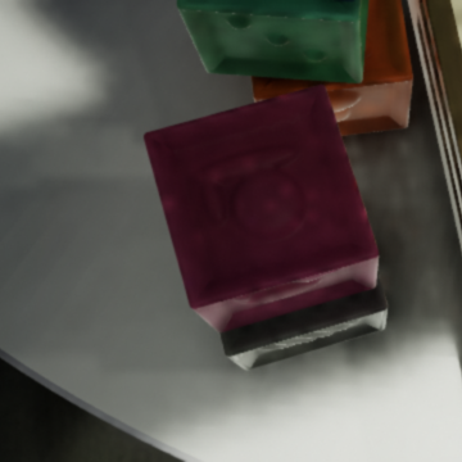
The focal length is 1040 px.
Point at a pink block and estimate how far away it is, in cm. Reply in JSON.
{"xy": [285, 227], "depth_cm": 29.1}
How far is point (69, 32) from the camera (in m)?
0.41
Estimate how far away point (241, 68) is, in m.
0.35
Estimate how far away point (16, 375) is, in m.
1.11
